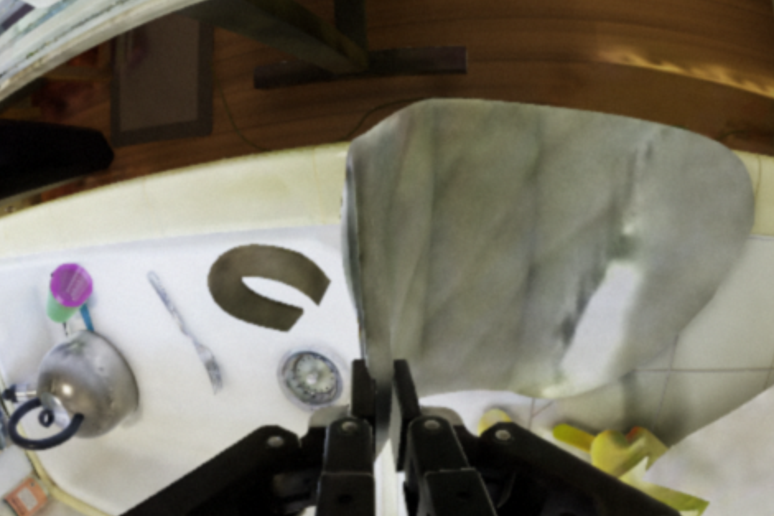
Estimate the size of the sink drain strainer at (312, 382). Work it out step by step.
Actual size ≈ 7.5 cm
Endpoints: (312, 354), (312, 405)
Size in pixels = 405 − 354 = 51 px
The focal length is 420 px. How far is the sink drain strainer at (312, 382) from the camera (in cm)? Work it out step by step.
Depth = focal length × actual size / size in pixels = 420 × 7.5 / 51 = 61.8 cm
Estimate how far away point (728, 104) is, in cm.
75.1
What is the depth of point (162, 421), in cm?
70.8
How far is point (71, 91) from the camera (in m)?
1.380
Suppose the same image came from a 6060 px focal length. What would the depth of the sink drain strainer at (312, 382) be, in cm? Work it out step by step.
Depth = focal length × actual size / size in pixels = 6060 × 7.5 / 51 = 891.2 cm
